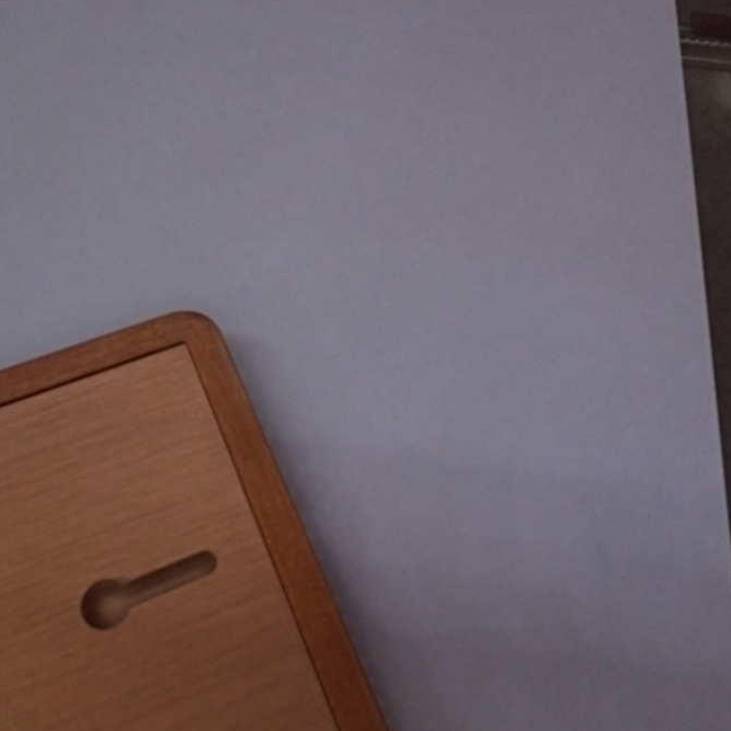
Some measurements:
I'm wondering how far point x=681, y=364 is from point x=480, y=86. [cm] -> approximately 11.7 cm
Is point x=315, y=403 or point x=600, y=117 the nearer one? -> point x=315, y=403
does point x=681, y=710 sit closer to the lens than point x=681, y=364 does
Write 1 for yes and 0 for no. -> 1
From where this photo was taken, how far away is point x=480, y=86 in cm? -> approximately 27.4 cm
Camera-to-point x=362, y=595 range in cm? -> approximately 18.8 cm
